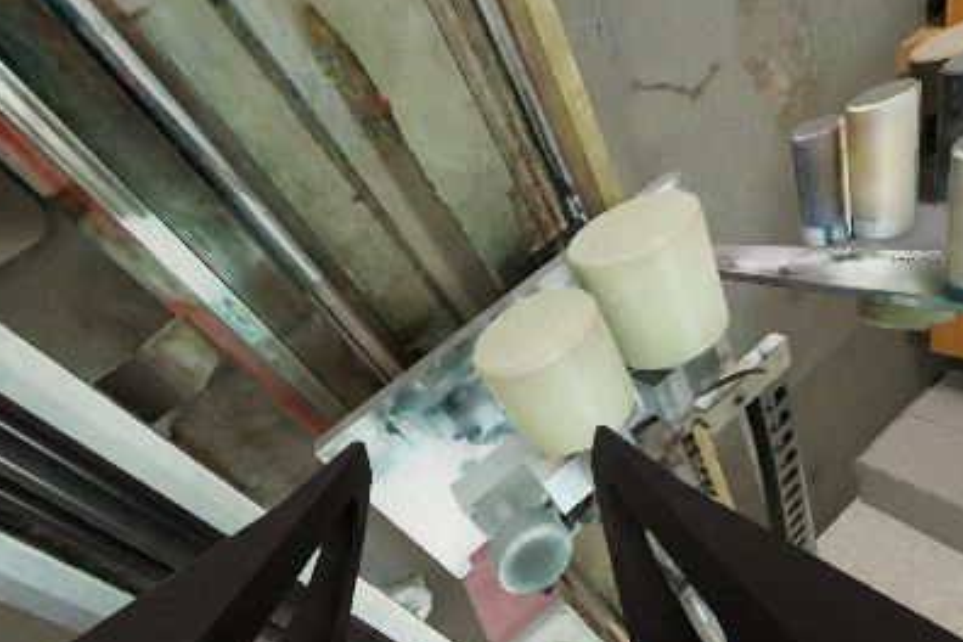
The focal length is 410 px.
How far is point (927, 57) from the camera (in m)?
0.255
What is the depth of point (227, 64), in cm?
29.5
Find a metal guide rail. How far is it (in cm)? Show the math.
Position in the image: (186, 130)
Opposite edges: (156, 148), (201, 107)
Apparent span = sqrt((201 - 156)^2 + (148 - 107)^2) = 61 px
Actual span ≈ 4.2 cm
Distance = focal length * actual span / apparent span = 410 * 4.2 / 61 = 28.2 cm
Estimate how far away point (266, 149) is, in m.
0.319
